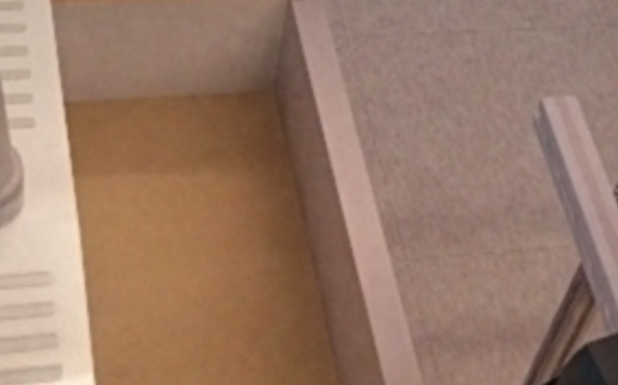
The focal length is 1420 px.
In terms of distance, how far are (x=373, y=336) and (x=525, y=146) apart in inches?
32.28

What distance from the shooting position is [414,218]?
4.729 feet

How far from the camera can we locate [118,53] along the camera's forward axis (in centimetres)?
90.0

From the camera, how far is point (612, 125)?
155.5 cm

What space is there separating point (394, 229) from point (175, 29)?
0.581m

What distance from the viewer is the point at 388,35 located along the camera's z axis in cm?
159.8

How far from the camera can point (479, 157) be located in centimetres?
150.3

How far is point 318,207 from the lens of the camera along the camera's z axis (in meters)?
0.842

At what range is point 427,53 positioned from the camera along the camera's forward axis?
1.589 m

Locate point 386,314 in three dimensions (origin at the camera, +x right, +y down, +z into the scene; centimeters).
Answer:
(4.1, 6.4, 74.3)

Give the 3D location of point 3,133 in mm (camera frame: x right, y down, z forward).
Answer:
(-149, -29, 699)

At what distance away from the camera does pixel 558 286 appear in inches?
55.53

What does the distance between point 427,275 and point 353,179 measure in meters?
0.616

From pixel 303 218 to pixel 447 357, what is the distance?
494 millimetres

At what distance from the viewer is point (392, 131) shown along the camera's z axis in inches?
59.47

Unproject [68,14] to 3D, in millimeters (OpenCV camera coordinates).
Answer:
(-145, -107, 866)
